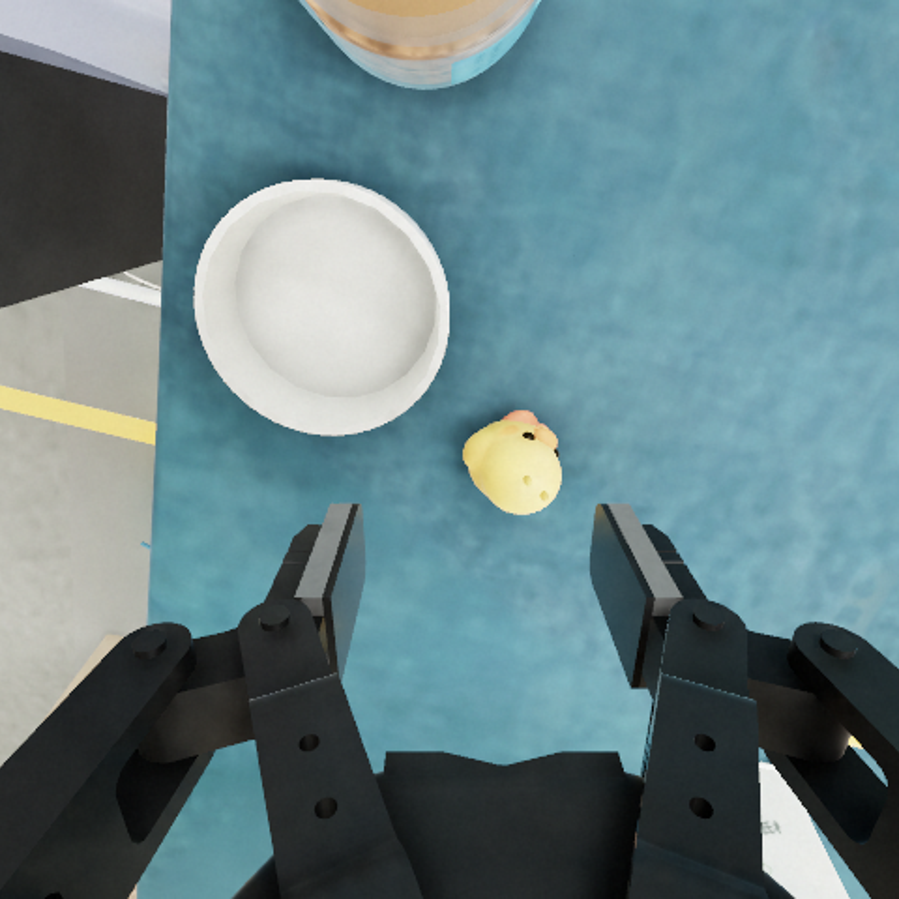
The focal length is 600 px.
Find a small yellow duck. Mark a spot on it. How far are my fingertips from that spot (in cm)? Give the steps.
Where the fingertips would meet: at (478, 542), depth ≈ 14.3 cm
Small yellow duck: at (519, 459), depth ≈ 19.9 cm
Ahead = object depth − fingertip depth = 19.9 − 14.3 = 5.6 cm
Right of the fingertips ≈ 1.6 cm
Down from the fingertips ≈ -1.9 cm
Total distance = √(ahead² + right² + down²) = √(5.6² + 1.6² + (-1.9)²) = 6.1 cm
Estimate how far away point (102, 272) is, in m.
0.47
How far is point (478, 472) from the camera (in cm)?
21.0
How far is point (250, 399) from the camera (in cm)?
18.2
